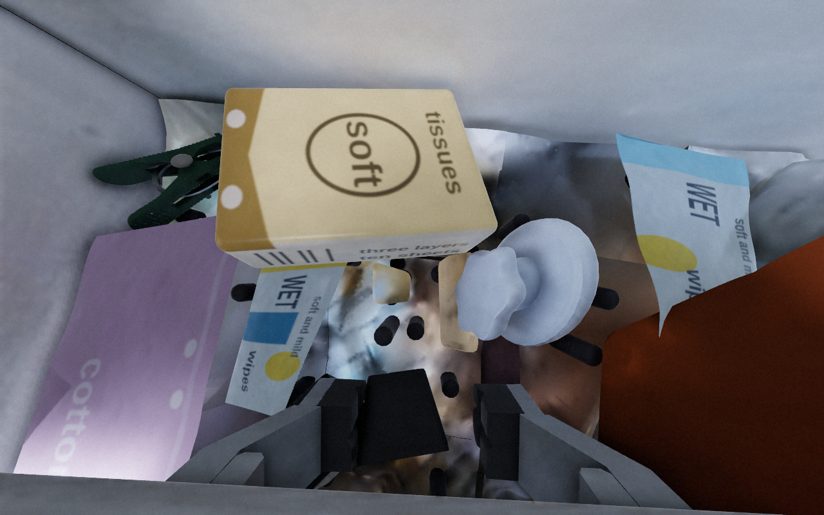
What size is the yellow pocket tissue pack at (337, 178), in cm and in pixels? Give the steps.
Actual span: about 7.2 cm
Opposite edges: (218, 178), (482, 178)
Apparent span = 482 - 218 = 264 px
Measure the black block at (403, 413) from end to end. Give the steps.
Actual span: about 2.3 cm
Opposite edges: (361, 421), (436, 408)
Apparent span = sqrt((436 - 361)^2 + (421 - 408)^2) = 76 px
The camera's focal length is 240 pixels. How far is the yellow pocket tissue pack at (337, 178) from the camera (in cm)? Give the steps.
Distance = focal length * actual span / apparent span = 240 * 7.2 / 264 = 6.5 cm
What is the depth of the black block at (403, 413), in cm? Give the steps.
Distance = focal length * actual span / apparent span = 240 * 2.3 / 76 = 7.3 cm
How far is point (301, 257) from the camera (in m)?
0.071
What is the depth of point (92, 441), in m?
0.073
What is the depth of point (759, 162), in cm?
10.4
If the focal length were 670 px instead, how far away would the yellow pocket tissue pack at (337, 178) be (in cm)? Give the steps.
Distance = focal length * actual span / apparent span = 670 * 7.2 / 264 = 18.3 cm
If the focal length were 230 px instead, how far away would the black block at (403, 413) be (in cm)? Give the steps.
Distance = focal length * actual span / apparent span = 230 * 2.3 / 76 = 7.0 cm
